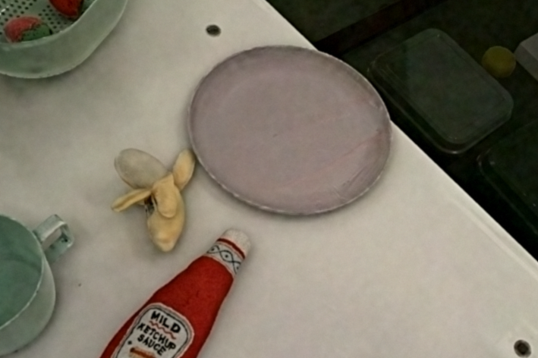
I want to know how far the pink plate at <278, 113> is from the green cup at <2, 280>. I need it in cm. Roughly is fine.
38 centimeters
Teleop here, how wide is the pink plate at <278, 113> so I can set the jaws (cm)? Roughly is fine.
27 centimeters
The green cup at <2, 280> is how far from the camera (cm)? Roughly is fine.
58 centimeters
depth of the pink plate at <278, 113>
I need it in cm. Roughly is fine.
75 centimeters
